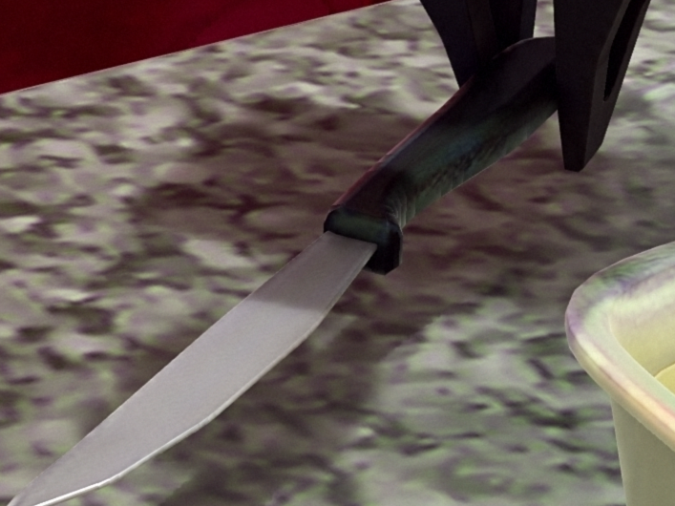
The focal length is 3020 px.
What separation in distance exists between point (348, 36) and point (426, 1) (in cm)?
12.1

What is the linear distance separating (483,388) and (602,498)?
4.3 centimetres

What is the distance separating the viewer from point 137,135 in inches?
26.21

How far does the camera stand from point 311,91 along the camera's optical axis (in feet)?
2.25

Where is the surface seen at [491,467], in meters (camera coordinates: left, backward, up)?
(-0.028, -0.544, -0.039)

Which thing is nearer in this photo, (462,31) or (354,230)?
(354,230)

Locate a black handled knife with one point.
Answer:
(436,162)

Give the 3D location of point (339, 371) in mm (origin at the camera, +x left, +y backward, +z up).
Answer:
(0, -574, -23)

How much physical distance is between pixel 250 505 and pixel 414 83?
0.18 metres

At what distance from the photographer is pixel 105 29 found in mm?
843

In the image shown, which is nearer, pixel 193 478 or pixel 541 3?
pixel 193 478

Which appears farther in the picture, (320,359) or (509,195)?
(509,195)

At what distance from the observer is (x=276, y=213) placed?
0.63 meters

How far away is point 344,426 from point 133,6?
0.31 metres

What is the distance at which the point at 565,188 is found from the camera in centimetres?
64.3

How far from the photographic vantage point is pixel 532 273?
609mm

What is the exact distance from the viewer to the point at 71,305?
23.52 inches

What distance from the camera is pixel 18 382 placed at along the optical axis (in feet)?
1.87
